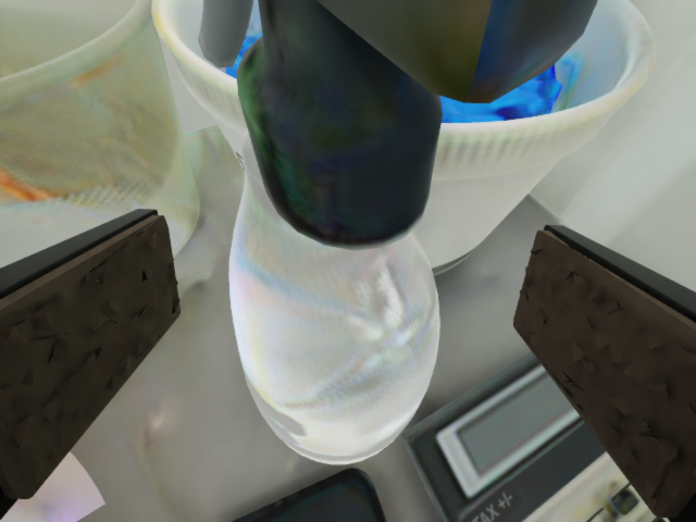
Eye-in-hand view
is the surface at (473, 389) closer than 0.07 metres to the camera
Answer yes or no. No.
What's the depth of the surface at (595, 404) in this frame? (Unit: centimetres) That's 5.7 centimetres.
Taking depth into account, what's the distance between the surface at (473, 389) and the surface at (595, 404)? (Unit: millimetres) Roughly 114 millimetres.
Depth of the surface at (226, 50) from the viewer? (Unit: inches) That's 3.1 inches.
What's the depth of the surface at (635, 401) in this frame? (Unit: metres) It's 0.050 metres away.
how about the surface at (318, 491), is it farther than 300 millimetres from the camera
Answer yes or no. No.
